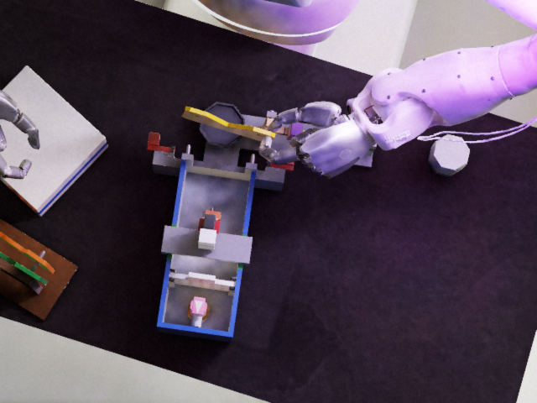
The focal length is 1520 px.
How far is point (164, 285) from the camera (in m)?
2.50
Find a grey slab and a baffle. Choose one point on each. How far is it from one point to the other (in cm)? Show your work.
Grey slab: at (194, 244), depth ≈ 250.3 cm
Baffle: at (194, 278), depth ≈ 247.3 cm
Gap across the image ≈ 5.4 cm
Depth gap = 250.3 - 247.3 = 3.0 cm
Total distance = sqrt(gap across the image^2 + depth gap^2) = sqrt(5.4^2 + 3.0^2) = 6.2 cm
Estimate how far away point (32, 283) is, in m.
2.47
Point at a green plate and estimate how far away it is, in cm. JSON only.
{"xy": [41, 280], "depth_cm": 246.1}
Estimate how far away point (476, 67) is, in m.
2.29
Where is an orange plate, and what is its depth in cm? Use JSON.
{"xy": [28, 253], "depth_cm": 243.3}
